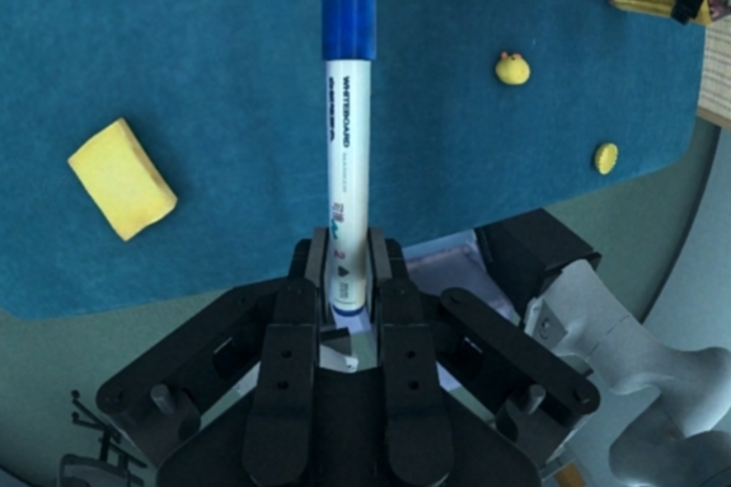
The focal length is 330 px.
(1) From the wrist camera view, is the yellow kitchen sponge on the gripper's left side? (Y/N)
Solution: Y
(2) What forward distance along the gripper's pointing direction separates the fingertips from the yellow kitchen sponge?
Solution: about 11.0 cm
